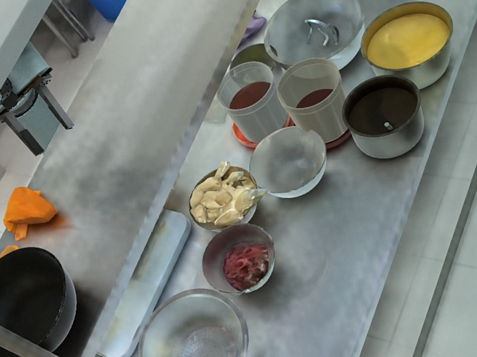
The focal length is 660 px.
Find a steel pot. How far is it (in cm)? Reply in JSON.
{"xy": [394, 99], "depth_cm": 146.3}
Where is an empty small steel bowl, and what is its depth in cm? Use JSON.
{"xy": [285, 162], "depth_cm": 159.8}
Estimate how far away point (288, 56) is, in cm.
174.1
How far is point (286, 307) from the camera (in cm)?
142.6
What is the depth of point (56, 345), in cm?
103.3
